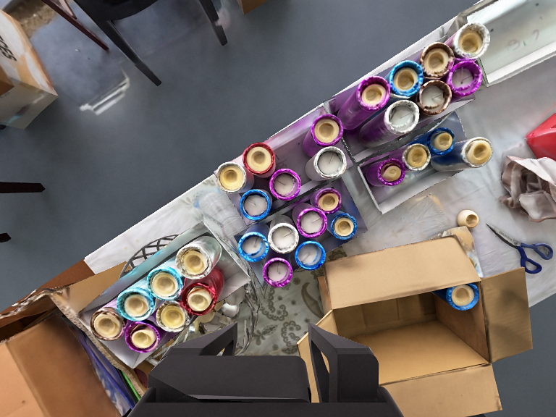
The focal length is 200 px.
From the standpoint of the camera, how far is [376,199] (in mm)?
435

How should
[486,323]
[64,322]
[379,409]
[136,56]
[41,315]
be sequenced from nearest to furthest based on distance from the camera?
[379,409], [486,323], [64,322], [41,315], [136,56]

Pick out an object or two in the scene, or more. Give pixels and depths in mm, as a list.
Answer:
- tall silver candle [400, 116]: 320 mm
- small purple candle [383, 171]: 375 mm
- tall purple candle [361, 110]: 323 mm
- beige cloth rag [524, 189]: 412 mm

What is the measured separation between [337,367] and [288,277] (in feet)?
0.815

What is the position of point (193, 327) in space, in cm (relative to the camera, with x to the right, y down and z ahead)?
(-16.5, 23.3, 39.0)

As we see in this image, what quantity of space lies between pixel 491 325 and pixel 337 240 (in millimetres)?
279

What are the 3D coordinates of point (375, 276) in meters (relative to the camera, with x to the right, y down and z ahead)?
(0.166, 0.117, 0.341)

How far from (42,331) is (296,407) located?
1.647 ft

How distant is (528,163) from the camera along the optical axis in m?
0.389

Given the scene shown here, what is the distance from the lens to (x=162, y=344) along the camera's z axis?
1.076 feet

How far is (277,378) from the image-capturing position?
8.4 cm

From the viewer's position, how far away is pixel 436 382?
342mm

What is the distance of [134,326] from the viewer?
30.4 cm

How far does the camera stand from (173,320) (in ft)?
0.998

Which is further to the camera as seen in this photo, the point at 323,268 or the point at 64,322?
the point at 64,322

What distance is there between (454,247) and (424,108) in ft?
0.783

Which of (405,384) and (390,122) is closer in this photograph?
(390,122)

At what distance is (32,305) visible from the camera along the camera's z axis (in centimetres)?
32.4
